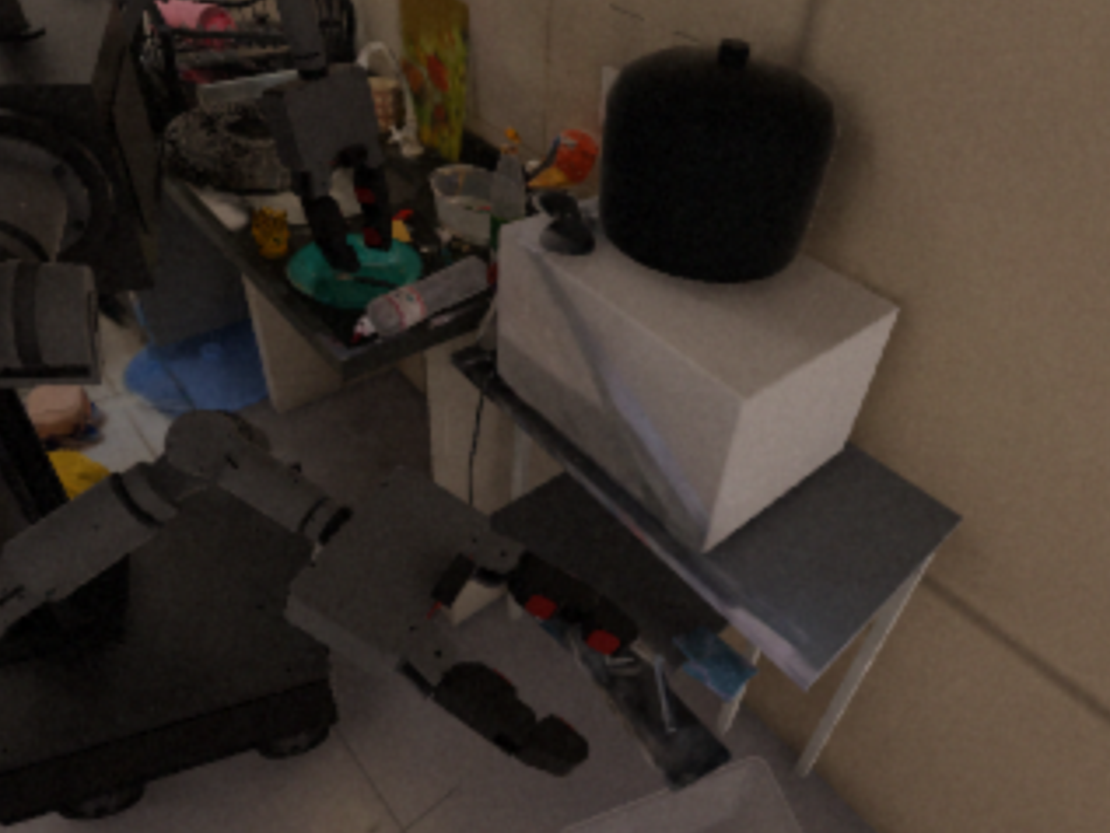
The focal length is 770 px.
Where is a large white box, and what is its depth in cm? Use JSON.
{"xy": [653, 362], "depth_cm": 95.4}
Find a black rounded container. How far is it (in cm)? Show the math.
Position in the image: (712, 211)
Edges: (676, 276), (743, 42)
Span in pixels = √((743 - 676)² + (276 - 42)²) = 243 px
True span ≈ 30.4 cm
Distance = focal length × true span / span in pixels = 770 × 30.4 / 243 = 96.3 cm
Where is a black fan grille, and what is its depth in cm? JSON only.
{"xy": [267, 169], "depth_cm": 154.4}
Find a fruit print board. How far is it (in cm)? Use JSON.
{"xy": [442, 75], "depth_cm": 169.7}
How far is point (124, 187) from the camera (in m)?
0.830
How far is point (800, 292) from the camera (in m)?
1.055
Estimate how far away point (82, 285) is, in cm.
61.7
